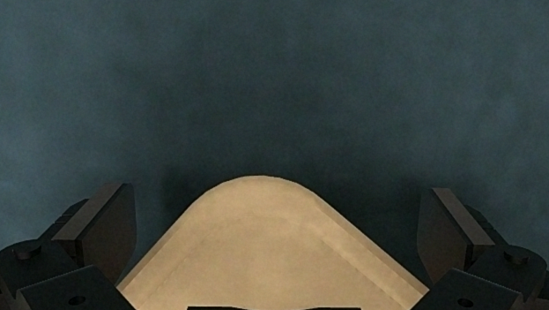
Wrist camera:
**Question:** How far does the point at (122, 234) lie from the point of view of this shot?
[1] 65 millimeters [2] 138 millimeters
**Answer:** 2

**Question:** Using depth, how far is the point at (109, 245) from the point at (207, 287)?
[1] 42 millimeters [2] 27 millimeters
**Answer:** 2

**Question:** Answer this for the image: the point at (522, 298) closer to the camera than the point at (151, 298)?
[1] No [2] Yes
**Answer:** 2

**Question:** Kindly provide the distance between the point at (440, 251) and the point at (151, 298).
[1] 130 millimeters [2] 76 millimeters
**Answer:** 2

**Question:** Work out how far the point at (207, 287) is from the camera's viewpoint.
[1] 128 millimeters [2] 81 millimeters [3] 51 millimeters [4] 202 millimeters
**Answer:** 1

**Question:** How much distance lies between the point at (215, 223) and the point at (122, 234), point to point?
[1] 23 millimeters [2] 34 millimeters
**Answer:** 2

